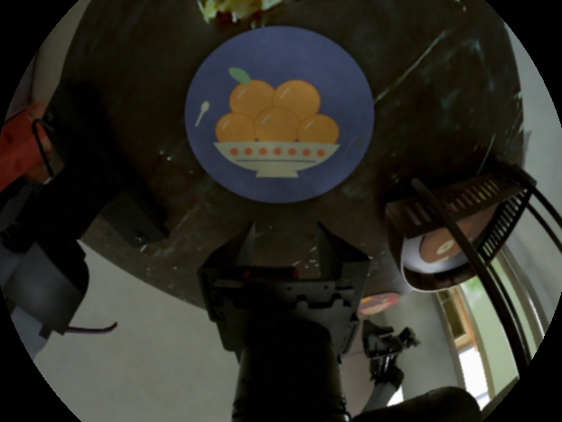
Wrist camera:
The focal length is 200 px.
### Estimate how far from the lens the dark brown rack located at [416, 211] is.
Around 153 mm.

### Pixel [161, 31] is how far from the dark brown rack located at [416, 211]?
Around 263 mm.

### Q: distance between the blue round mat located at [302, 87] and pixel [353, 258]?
Around 126 mm.

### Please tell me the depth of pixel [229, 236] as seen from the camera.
Around 239 mm.

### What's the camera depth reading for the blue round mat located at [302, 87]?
Around 129 mm.

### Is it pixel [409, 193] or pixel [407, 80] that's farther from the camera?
Pixel [409, 193].

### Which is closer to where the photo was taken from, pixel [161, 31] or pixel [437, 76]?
Pixel [161, 31].

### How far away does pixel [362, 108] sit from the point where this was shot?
Around 138 mm.

